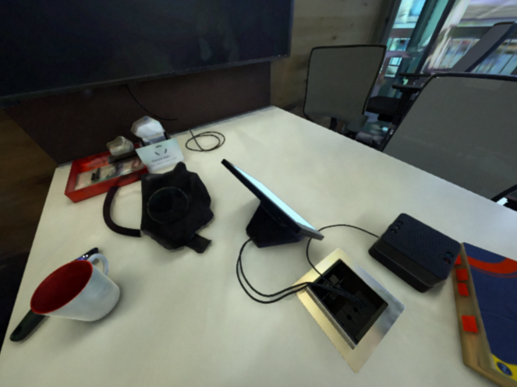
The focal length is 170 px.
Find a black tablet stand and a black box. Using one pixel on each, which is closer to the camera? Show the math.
Black tablet stand: at (272, 223), depth ≈ 45.9 cm
Black box: at (417, 255), depth ≈ 35.5 cm
Compare the depths: 35.5 < 45.9
Answer: black box
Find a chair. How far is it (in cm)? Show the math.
Position in the image: (342, 78)
Opposite edges: (307, 76), (371, 92)
Span in the image = √((371 − 307)² + (92 − 76)²) = 66 px
True span ≈ 47.0 cm
Depth = focal length × true span ÷ span in the image = 170 × 47.0 ÷ 66 = 121.1 cm
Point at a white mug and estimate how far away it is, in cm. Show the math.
Position in the image: (90, 290)
Opposite edges: (62, 266), (83, 320)
Span in the image = √((83 − 62)² + (320 − 266)²) = 58 px
True span ≈ 11.0 cm
Depth = focal length × true span ÷ span in the image = 170 × 11.0 ÷ 58 = 32.2 cm
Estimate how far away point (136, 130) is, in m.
0.778
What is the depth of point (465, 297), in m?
0.336
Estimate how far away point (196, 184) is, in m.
0.571
